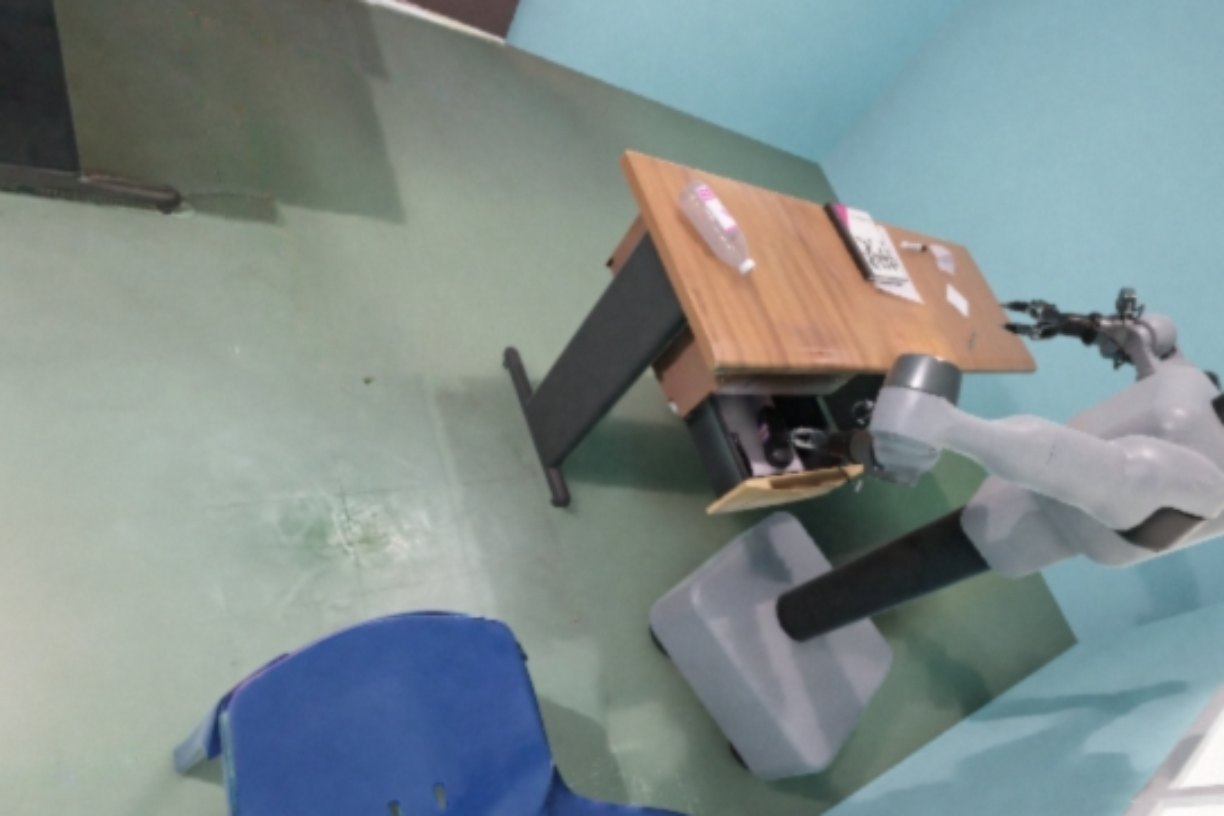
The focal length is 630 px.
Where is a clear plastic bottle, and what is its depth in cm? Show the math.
Location: (722, 228)
Opposite edges: (685, 185), (743, 262)
Span in pixels = sqrt((743 - 685)^2 + (262 - 185)^2) = 96 px
True span ≈ 17.8 cm
Distance = focal length * true span / span in pixels = 630 * 17.8 / 96 = 116.8 cm
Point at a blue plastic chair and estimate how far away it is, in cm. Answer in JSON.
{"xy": [361, 754], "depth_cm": 81.3}
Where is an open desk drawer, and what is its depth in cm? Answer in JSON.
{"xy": [720, 465], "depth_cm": 126.6}
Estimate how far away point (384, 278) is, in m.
1.642
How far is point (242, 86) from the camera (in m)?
1.662
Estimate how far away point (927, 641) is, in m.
2.233
